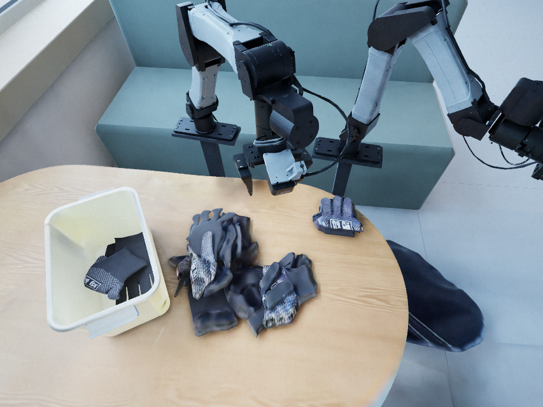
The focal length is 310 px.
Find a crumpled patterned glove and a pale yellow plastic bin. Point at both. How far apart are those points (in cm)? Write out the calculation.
Crumpled patterned glove: pixel (281, 304), depth ≈ 66.1 cm
Pale yellow plastic bin: pixel (74, 256), depth ≈ 66.6 cm
Difference in the image plane ≈ 45.6 cm
Depth difference = 66.6 − 66.1 = 0.5 cm
Total distance = √(difference in the image plane² + depth difference²) = √(45.6² + 0.5²) = 45.6 cm
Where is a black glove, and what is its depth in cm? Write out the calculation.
Pixel: (246, 281)
Edges: (242, 317), (244, 265)
Apparent size = √((244 − 242)² + (317 − 265)²) = 52 px
Actual size ≈ 11.7 cm
Distance = focal length × actual size / apparent size = 310 × 11.7 / 52 = 69.8 cm
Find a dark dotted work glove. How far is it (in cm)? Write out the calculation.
Pixel: (102, 273)
Edges: (97, 291), (129, 252)
Apparent size = √((129 − 97)² + (291 − 252)²) = 50 px
Actual size ≈ 11.0 cm
Distance = focal length × actual size / apparent size = 310 × 11.0 / 50 = 68.2 cm
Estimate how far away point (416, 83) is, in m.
1.460
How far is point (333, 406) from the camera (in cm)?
57.7
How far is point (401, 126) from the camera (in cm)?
128.3
